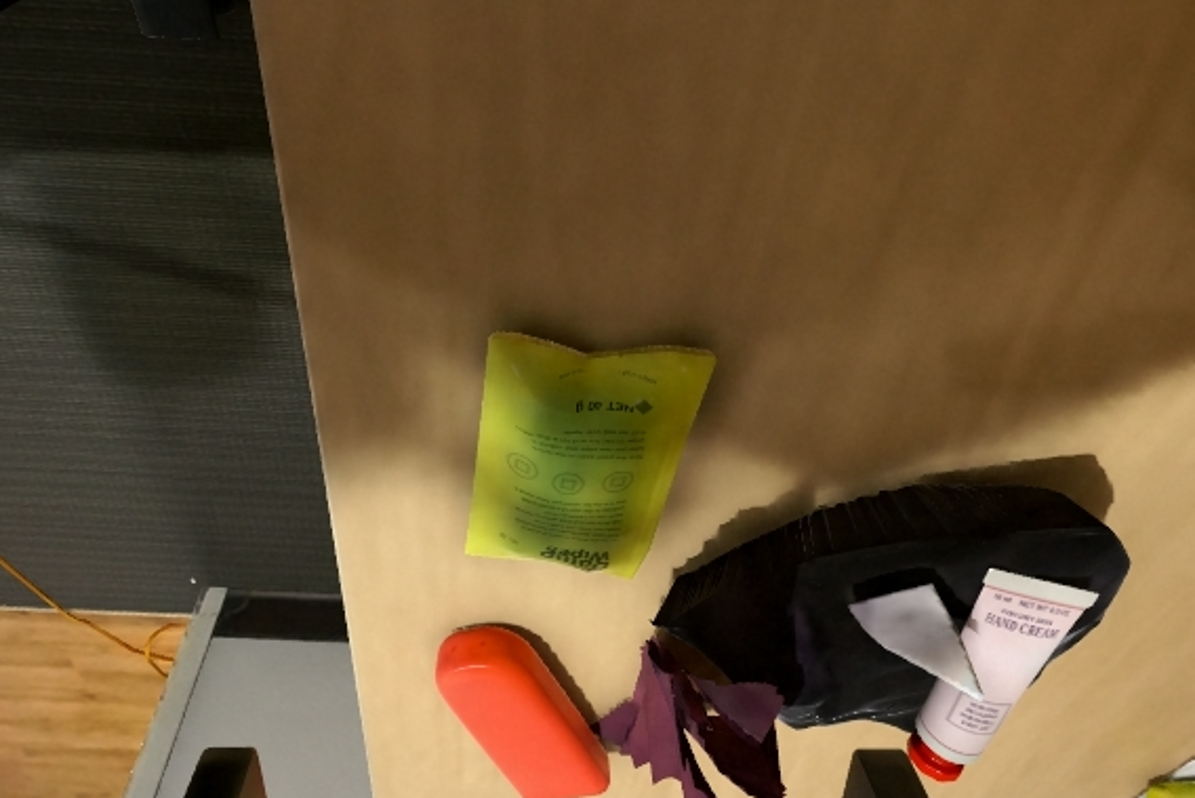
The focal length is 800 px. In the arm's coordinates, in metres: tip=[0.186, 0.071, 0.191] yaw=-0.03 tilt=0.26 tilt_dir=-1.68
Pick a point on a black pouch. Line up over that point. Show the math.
Black pouch: pixel (893, 628)
Going straight down, the gripper lands at: (548, 317)
Gap right in the picture ~ 0.101 m
Gap up in the picture ~ -0.078 m
Picture right, in the arm's axes = (cos(yaw), sin(yaw)) = (cos(-0.03), sin(-0.03)) = (1.000, -0.030)
Picture up, in the arm's axes = (-sin(yaw), cos(yaw)) = (0.030, 1.000)
Move = gap right * picture right + gap up * picture up = 0.101 * (1.000, -0.030) + (-0.078) * (0.030, 1.000) = (0.099, -0.081) m
New position = tip + move = (0.186, 0.071) + (0.099, -0.081) = (0.285, -0.010) m
Distance to move = sqrt(0.099**2 + (-0.081)**2) = 0.128 m
Lined up before the move (within 0.02 m)? 0.128 >= 0.02, so no
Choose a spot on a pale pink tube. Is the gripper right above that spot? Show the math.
Pale pink tube: pixel (991, 630)
Going straight down, the gripper lands at: (548, 317)
Gap right in the picture ~ 0.130 m
Gap up in the picture ~ -0.078 m
Picture right, in the arm's axes = (cos(yaw), sin(yaw)) = (cos(-0.03), sin(-0.03)) = (1.000, -0.030)
Picture up, in the arm's axes = (-sin(yaw), cos(yaw)) = (0.030, 1.000)
Move = gap right * picture right + gap up * picture up = 0.130 * (1.000, -0.030) + (-0.078) * (0.030, 1.000) = (0.128, -0.082) m
New position = tip + move = (0.186, 0.071) + (0.128, -0.082) = (0.314, -0.011) m
Distance to move = sqrt(0.128**2 + (-0.082)**2) = 0.152 m
Lined up (within 0.02 m)? 0.152 >= 0.02, so no
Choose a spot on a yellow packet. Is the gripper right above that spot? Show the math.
Yellow packet: pixel (577, 500)
Going straight down, the gripper lands at: (548, 317)
Gap right in the picture ~ 0.011 m
Gap up in the picture ~ -0.052 m
Picture right, in the arm's axes = (cos(yaw), sin(yaw)) = (cos(-0.03), sin(-0.03)) = (1.000, -0.030)
Picture up, in the arm's axes = (-sin(yaw), cos(yaw)) = (0.030, 1.000)
Move = gap right * picture right + gap up * picture up = 0.011 * (1.000, -0.030) + (-0.052) * (0.030, 1.000) = (0.009, -0.052) m
New position = tip + move = (0.186, 0.071) + (0.009, -0.052) = (0.195, 0.019) m
Distance to move = sqrt(0.009**2 + (-0.052)**2) = 0.053 m
Lined up (within 0.02 m)? 0.053 >= 0.02, so no
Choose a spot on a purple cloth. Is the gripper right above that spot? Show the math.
Purple cloth: pixel (667, 754)
Going straight down, the gripper lands at: (548, 317)
Gap right in the picture ~ 0.048 m
Gap up in the picture ~ -0.172 m
Picture right, in the arm's axes = (cos(yaw), sin(yaw)) = (cos(-0.03), sin(-0.03)) = (1.000, -0.030)
Picture up, in the arm's axes = (-sin(yaw), cos(yaw)) = (0.030, 1.000)
Move = gap right * picture right + gap up * picture up = 0.048 * (1.000, -0.030) + (-0.172) * (0.030, 1.000) = (0.043, -0.173) m
New position = tip + move = (0.186, 0.071) + (0.043, -0.173) = (0.229, -0.102) m
Distance to move = sqrt(0.043**2 + (-0.173)**2) = 0.178 m
Lined up (within 0.02 m)? 0.178 >= 0.02, so no
